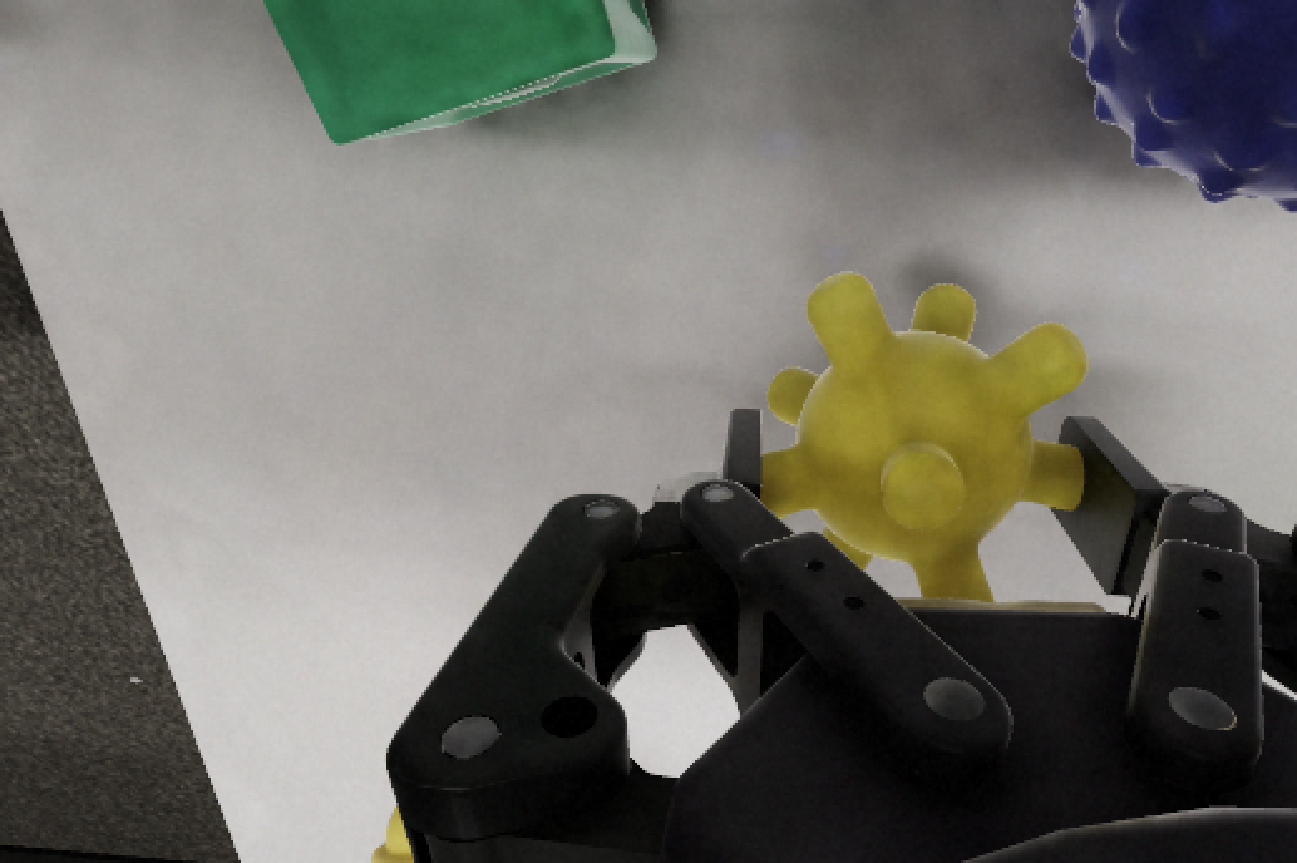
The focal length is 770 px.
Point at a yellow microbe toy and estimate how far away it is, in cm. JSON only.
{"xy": [914, 460], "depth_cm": 12.5}
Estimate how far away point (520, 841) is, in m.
0.08
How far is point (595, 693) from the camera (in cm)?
8.4
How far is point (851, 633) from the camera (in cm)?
8.7
